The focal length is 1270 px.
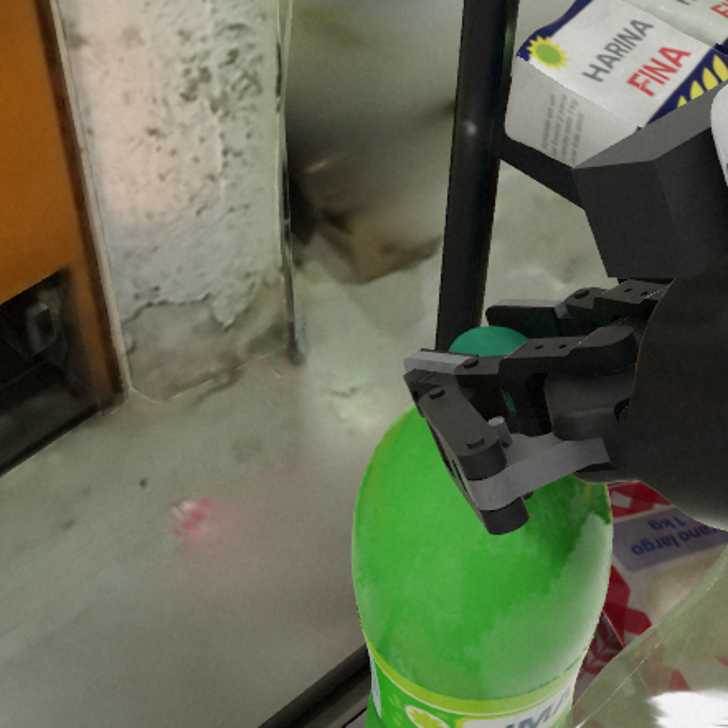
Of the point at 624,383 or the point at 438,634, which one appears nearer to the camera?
the point at 624,383

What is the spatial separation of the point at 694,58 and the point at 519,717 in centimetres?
47.7

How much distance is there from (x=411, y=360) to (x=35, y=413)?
70.25 inches

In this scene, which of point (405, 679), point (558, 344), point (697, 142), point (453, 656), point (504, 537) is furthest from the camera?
point (405, 679)

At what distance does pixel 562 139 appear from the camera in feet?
2.693

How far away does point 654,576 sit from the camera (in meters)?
0.684

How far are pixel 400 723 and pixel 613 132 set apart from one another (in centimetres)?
41.4

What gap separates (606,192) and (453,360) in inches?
5.66

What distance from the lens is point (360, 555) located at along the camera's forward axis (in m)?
0.473

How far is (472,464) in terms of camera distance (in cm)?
32.2

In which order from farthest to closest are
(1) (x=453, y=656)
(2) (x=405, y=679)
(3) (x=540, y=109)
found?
1. (3) (x=540, y=109)
2. (2) (x=405, y=679)
3. (1) (x=453, y=656)

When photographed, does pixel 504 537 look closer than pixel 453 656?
Yes

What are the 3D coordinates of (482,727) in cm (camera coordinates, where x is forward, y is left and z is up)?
(50.7, -4.8, -14.7)

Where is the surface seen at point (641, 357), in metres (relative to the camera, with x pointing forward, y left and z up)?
(0.304, -0.067, 0.002)

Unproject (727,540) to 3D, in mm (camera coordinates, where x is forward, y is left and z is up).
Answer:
(704, -203, -99)

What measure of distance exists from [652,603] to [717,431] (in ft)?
1.362

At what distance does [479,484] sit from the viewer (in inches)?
12.74

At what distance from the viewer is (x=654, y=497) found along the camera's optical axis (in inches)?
29.19

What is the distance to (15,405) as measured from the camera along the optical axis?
212.2 cm

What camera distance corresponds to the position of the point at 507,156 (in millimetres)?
894

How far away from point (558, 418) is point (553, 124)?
0.525 m

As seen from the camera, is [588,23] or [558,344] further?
[588,23]

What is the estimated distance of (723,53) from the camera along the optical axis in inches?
32.73
